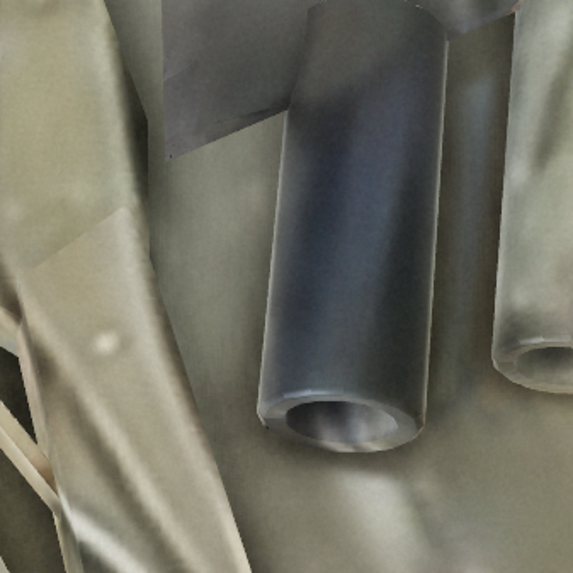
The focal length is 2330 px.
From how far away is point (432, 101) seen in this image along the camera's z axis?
0.33 meters

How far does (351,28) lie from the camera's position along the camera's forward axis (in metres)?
0.33

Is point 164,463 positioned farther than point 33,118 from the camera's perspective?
No

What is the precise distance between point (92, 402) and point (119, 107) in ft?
0.16

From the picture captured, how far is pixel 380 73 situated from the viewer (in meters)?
0.33

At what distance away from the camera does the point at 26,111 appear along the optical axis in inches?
13.15

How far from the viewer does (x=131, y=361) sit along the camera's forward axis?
317mm

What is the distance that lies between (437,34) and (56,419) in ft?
0.26

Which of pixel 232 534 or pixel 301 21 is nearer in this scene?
pixel 232 534

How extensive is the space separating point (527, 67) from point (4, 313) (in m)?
0.08

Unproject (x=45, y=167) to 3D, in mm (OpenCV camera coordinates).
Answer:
(-34, -17, 330)

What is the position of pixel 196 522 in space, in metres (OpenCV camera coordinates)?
(-0.012, 0.031, 0.308)

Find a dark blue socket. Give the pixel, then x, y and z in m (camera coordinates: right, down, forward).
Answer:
(364, 368), at (0.010, 0.011, 0.309)

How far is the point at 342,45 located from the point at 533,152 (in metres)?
0.03

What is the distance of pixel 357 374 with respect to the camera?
1.011ft

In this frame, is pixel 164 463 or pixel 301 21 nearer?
pixel 164 463

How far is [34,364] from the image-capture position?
314 millimetres

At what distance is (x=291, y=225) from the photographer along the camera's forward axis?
1.056 feet
